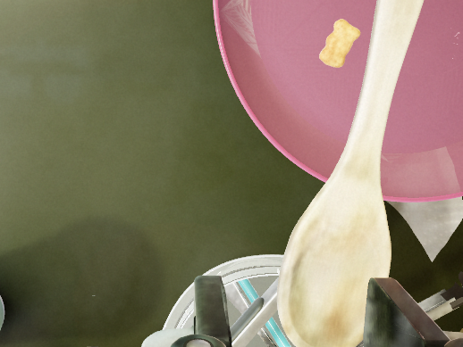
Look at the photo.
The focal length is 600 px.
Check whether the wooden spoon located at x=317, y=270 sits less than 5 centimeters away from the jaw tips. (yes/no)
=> no
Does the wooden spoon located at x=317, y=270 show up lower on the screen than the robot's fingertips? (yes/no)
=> no
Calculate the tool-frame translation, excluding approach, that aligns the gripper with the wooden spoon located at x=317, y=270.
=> 3.4 centimeters to the right; 3.2 centimeters down
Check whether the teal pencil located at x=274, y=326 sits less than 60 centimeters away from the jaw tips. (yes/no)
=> yes
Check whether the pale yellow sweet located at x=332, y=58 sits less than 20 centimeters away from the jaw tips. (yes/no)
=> yes
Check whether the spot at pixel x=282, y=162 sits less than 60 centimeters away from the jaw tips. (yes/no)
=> yes
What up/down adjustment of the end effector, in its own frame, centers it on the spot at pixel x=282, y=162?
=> 1.4 centimeters down
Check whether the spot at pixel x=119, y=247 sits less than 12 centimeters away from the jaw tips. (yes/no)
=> no
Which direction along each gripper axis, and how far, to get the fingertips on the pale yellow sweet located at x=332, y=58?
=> 4.0 centimeters to the right; 6.3 centimeters up; 12.6 centimeters forward
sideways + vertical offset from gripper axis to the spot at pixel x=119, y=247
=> 7.2 centimeters to the left; 7.7 centimeters down
